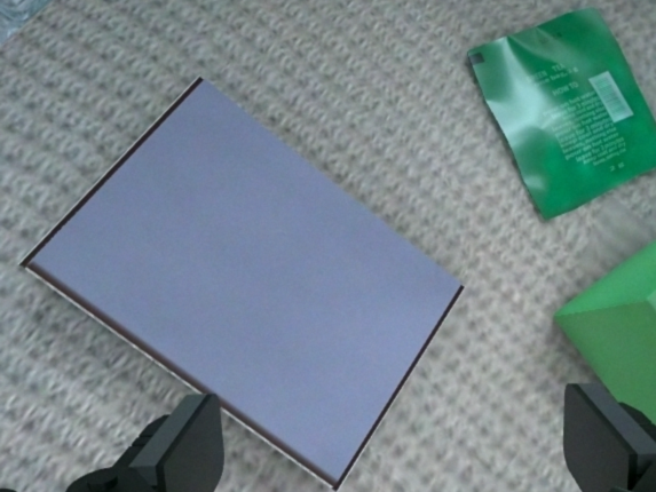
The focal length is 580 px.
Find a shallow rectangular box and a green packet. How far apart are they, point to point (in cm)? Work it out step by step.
Shallow rectangular box: at (287, 253), depth ≈ 21.6 cm
Green packet: at (560, 124), depth ≈ 29.9 cm
Offset across the image ≈ 14.6 cm
Depth offset = 29.9 - 21.6 = 8.3 cm
Total distance = √(offset across the image² + depth offset²) = √(14.6² + 8.3²) = 16.8 cm
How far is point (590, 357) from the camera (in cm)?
28.5
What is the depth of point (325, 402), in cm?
21.1
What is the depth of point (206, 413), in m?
0.136
